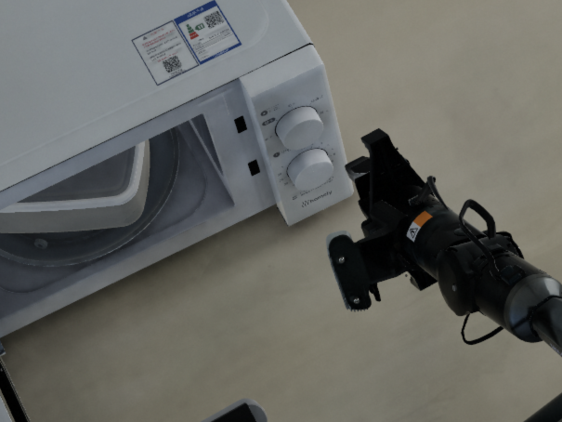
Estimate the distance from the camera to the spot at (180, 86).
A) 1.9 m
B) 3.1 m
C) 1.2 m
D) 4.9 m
A
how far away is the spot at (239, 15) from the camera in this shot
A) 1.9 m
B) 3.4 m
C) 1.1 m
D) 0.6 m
A
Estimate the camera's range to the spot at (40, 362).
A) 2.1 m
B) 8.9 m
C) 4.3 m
A
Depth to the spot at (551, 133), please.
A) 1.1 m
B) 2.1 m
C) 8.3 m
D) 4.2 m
B
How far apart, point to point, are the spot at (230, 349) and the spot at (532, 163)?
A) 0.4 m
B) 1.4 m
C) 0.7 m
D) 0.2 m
A
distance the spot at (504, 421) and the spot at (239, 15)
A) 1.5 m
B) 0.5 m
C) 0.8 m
B
